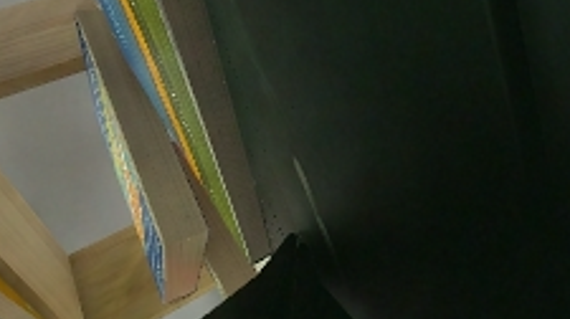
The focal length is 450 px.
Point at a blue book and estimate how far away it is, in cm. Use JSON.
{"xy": [183, 229], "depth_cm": 26.9}
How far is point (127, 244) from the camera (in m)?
0.732
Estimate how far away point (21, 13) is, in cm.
48.5
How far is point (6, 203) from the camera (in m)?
0.555
